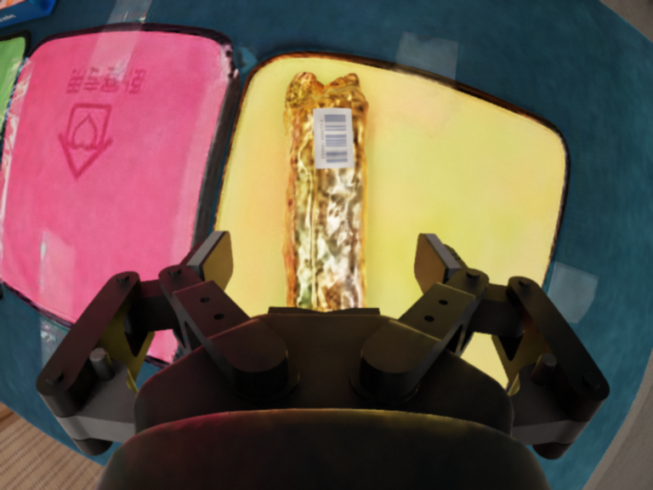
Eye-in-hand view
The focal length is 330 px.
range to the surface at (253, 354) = 0.060 meters
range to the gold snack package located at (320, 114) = 0.199 meters
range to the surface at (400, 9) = 0.236 meters
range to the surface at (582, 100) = 0.243 meters
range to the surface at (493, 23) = 0.236 meters
